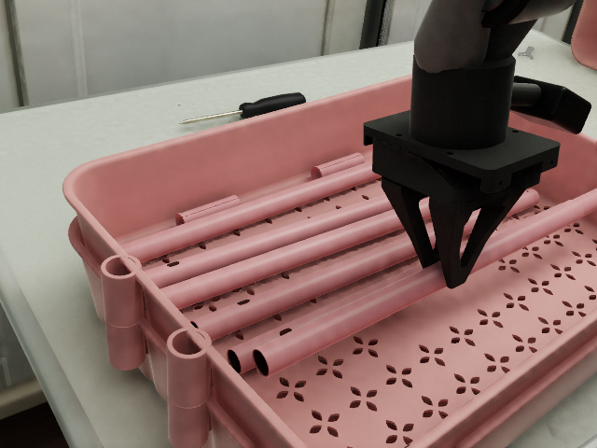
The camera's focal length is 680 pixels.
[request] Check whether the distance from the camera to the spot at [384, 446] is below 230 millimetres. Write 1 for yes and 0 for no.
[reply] 0
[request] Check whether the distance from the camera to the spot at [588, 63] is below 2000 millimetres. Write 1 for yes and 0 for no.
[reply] 1
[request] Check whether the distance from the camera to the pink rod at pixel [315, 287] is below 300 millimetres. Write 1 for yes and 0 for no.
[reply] 0
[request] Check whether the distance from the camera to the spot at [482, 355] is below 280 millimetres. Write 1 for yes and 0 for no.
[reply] 0
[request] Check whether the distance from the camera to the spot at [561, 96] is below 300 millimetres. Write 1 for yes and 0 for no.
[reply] 0
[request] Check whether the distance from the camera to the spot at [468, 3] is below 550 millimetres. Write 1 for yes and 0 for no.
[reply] 1
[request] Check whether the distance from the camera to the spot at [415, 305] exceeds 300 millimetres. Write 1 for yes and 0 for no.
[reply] 1
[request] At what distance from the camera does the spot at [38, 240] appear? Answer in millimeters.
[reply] ~564 millimetres
